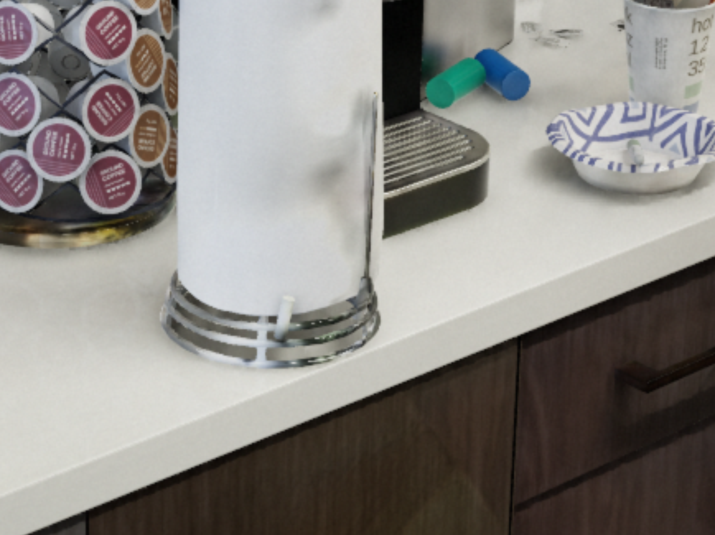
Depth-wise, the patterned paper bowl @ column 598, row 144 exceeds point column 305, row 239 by 0.43 m.
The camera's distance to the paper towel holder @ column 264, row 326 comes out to 2.45 m.
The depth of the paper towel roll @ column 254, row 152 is 2.40 m.
